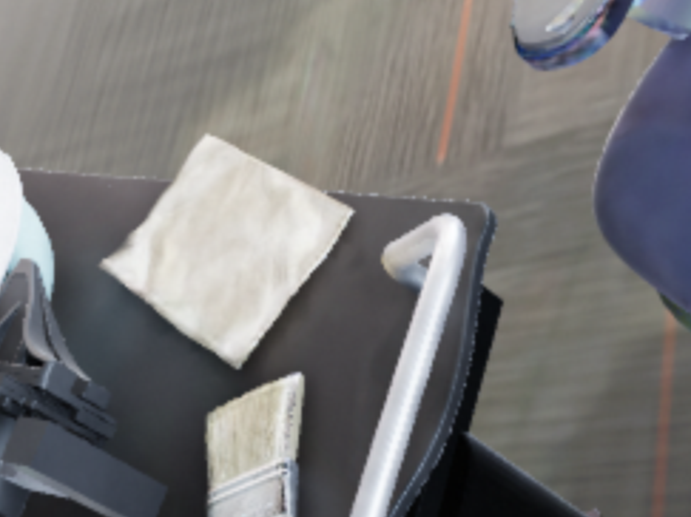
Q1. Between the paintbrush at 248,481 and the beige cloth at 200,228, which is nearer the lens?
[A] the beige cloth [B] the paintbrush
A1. [B]

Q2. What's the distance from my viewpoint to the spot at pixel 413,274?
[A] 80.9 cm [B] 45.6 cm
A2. [A]

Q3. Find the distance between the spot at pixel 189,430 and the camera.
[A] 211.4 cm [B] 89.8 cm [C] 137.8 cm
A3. [B]

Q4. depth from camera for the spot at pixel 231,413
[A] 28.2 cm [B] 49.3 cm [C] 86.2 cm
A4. [C]

